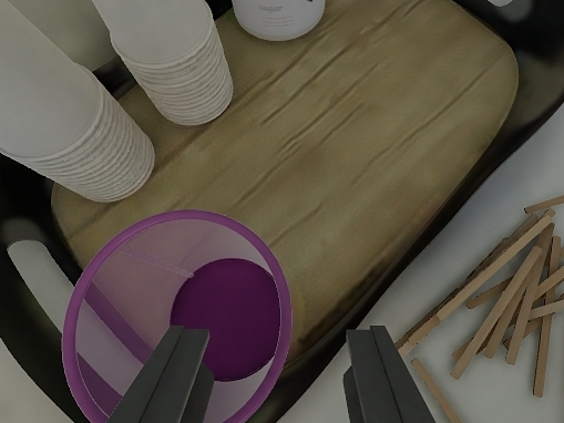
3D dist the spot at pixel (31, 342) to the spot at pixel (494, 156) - 32.1 cm
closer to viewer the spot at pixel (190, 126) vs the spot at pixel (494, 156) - The spot at pixel (494, 156)
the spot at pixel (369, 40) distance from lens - 28.4 cm
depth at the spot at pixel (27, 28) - 14.9 cm
